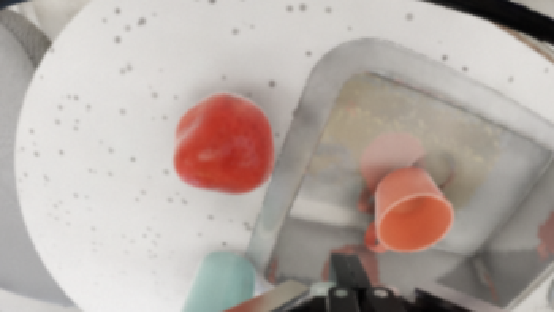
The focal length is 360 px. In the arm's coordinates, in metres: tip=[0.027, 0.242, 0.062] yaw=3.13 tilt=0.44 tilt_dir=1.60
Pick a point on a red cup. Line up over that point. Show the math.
Red cup: at (428, 216)
Where the gripper would land: (326, 152)
Offset right in the picture ≈ 0.085 m
Offset up in the picture ≈ -0.044 m
Picture right, in the arm's axes = (cos(yaw), sin(yaw)) = (cos(3.13), sin(3.13)) = (-1.000, 0.012)
Picture up, in the arm's axes = (-sin(yaw), cos(yaw)) = (-0.012, -1.000)
Move = offset right × picture right + offset up × picture up = 0.085 × (-1.000, 0.012) + (-0.044) × (-0.012, -1.000) = (-0.084, 0.045) m
Target = tip + move = (0.027, 0.242) + (-0.084, 0.045) = (-0.057, 0.287) m
Length of the move = √((-0.084)² + 0.045²) = 0.095 m
Lined up to begin with (within 0.02 m)? 0.095 ≥ 0.02, so no
